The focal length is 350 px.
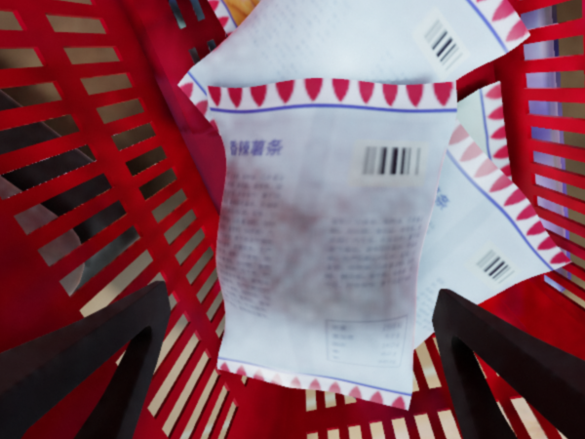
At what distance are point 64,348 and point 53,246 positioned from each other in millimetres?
182

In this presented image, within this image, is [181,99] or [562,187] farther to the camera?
[562,187]

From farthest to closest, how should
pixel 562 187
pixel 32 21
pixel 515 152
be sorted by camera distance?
pixel 562 187, pixel 515 152, pixel 32 21

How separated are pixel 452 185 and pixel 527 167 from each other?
58 mm

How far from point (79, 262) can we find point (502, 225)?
190 mm

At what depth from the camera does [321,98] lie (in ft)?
0.477

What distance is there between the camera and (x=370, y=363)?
156mm

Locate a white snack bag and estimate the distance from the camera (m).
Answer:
(341, 214), 0.135 m

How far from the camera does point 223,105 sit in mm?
153

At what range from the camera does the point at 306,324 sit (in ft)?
0.481

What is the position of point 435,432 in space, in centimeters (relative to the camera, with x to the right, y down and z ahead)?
(7.7, 11.5, 19.0)

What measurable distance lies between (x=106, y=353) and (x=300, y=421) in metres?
0.174

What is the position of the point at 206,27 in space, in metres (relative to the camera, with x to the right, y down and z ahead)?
(-0.047, -0.104, 0.188)

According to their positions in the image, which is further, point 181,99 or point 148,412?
point 181,99

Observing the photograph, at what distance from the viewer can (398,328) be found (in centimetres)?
14.6

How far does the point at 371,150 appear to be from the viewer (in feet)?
0.451

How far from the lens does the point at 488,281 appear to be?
182mm

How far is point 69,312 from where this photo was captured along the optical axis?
12.3 cm
